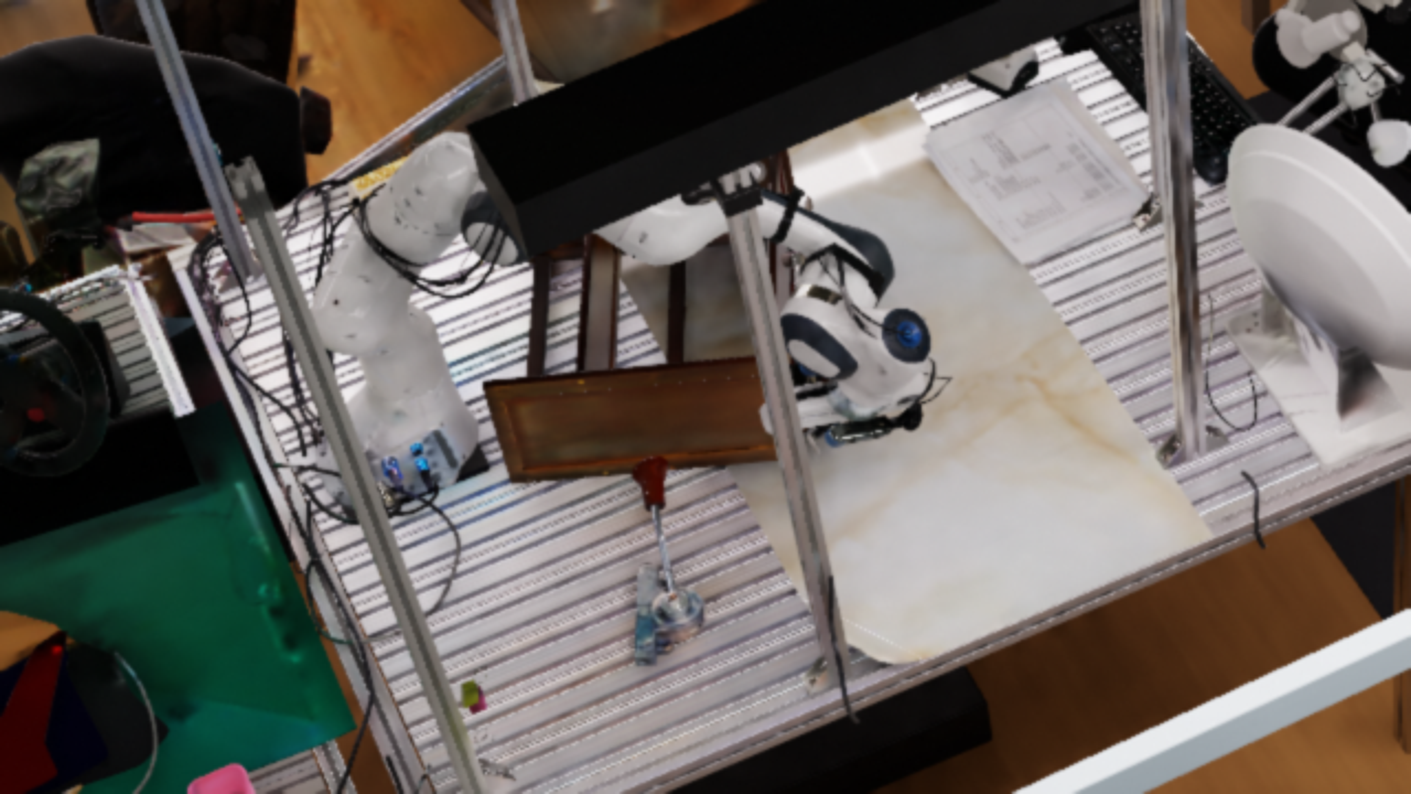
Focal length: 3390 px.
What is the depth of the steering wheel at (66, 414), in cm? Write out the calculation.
Real span ≈ 22.5 cm
Endpoints: (66, 315), (66, 474)
Span in pixels = 474 - 315 = 159 px
Distance = focal length * real span / span in pixels = 3390 * 22.5 / 159 = 479.7 cm
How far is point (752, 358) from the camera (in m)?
4.352
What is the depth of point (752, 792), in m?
4.938
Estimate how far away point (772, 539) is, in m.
4.408
